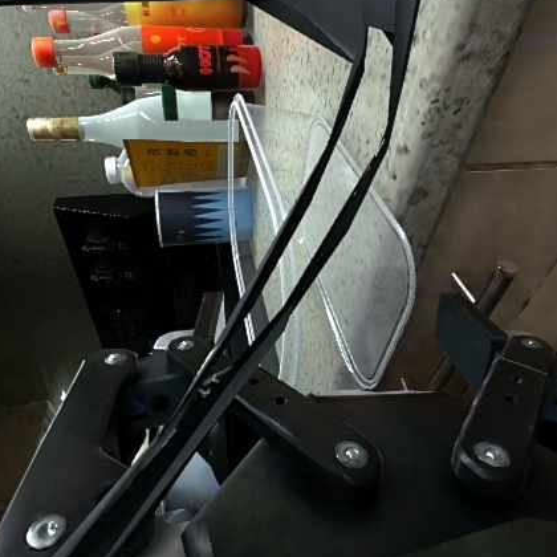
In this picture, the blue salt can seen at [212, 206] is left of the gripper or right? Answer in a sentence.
To center on the blue salt can seen at [212, 206], the arm must translate left.
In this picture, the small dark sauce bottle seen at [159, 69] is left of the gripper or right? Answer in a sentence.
To center on the small dark sauce bottle seen at [159, 69], the arm must translate left.
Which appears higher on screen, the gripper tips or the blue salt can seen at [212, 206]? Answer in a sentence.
In the photo, the blue salt can seen at [212, 206] appears higher than the gripper tips.
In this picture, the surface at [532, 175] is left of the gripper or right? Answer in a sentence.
To center on the surface at [532, 175], the arm must translate right.
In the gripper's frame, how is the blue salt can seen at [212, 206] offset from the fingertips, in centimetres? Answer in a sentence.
In the gripper's own frame, the offset from the fingertips to the blue salt can seen at [212, 206] is 9.5 centimetres left, 4.3 centimetres down and 41.3 centimetres forward.
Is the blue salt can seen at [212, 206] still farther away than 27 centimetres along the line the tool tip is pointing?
Yes
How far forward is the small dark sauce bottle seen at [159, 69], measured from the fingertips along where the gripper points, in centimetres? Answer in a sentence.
The gripper's remaining advance to be level with the small dark sauce bottle seen at [159, 69] is 31.2 centimetres.
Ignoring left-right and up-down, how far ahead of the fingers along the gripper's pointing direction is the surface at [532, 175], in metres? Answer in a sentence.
Projected onto the approach axis, the distance from the fingertips to the surface at [532, 175] comes to 0.071 metres.
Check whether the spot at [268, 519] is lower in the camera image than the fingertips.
Yes.
